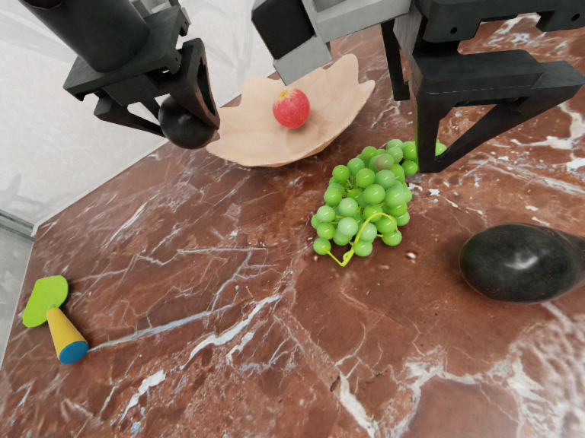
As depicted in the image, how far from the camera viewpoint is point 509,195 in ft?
0.792

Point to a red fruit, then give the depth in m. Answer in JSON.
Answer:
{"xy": [287, 101], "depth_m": 0.361}

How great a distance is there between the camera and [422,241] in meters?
0.244

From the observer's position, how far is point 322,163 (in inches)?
13.83

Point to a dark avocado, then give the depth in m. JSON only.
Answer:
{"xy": [522, 265], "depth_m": 0.157}

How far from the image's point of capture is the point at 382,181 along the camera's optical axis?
22.2 cm

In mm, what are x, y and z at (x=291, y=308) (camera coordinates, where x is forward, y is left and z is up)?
(249, 1, -92)

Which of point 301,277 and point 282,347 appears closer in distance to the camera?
point 282,347

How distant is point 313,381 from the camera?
20.8cm

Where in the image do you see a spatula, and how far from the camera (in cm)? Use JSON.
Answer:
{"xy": [67, 340], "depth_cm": 28.9}

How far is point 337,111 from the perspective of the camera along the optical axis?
14.56 inches

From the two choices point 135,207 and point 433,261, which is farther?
point 135,207

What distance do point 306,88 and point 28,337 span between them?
0.568 meters

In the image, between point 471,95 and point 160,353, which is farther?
point 160,353

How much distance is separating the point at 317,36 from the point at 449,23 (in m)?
0.065

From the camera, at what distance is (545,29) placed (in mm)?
99

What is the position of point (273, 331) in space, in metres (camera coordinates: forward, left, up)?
(0.243, 0.019, -0.112)

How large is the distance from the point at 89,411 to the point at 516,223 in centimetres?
43.8

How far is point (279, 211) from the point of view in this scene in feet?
1.077

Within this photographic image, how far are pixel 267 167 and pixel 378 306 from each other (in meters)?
0.259
